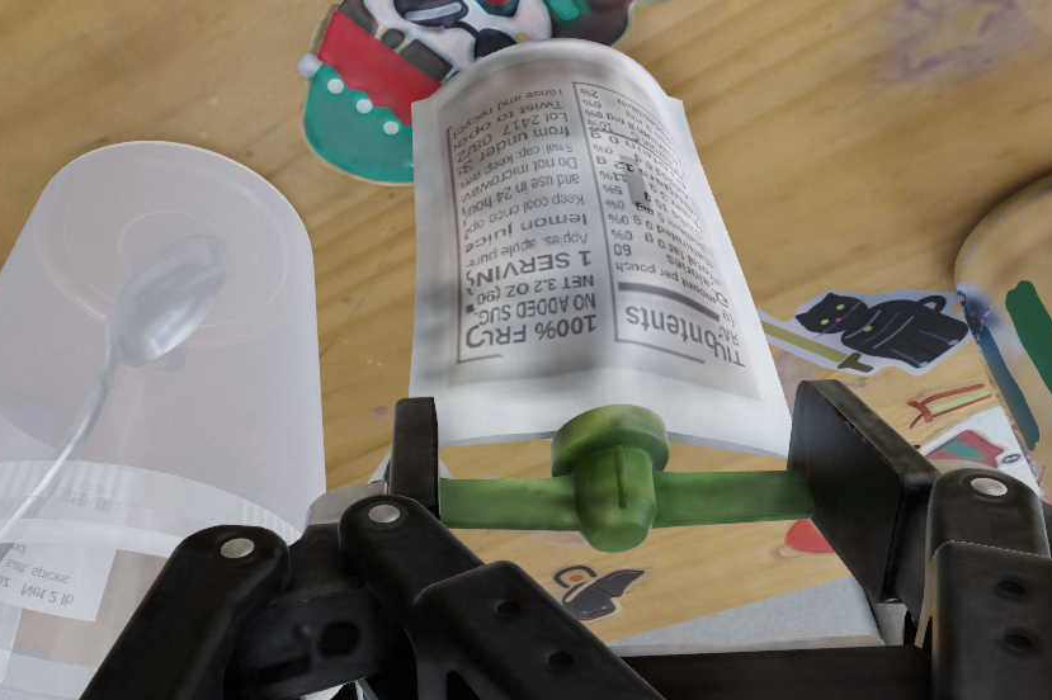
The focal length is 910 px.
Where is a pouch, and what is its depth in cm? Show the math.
Pixel: (536, 152)
Edge pixels: (416, 245), (733, 248)
Size in pixels = sqrt((733 - 416)^2 + (248 - 245)^2) = 317 px
True size ≈ 7.0 cm
Distance = focal length * true size / size in pixels = 910 * 7.0 / 317 = 20.1 cm
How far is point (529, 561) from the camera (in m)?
0.466
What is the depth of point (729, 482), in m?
0.155
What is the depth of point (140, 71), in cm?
24.2
